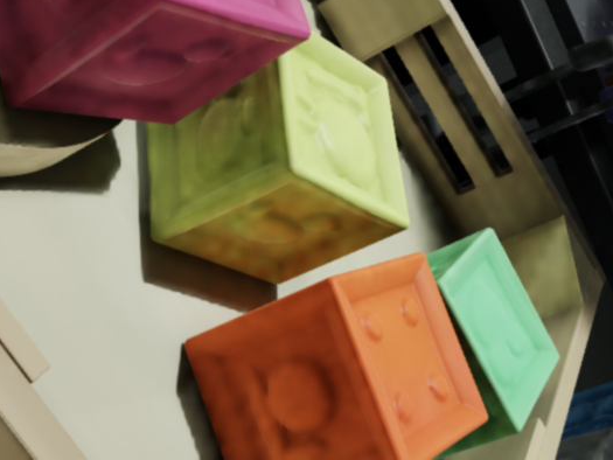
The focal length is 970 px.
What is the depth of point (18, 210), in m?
0.235
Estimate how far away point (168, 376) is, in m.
0.255
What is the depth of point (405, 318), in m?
0.269
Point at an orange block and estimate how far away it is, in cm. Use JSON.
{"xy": [332, 399], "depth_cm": 24.5}
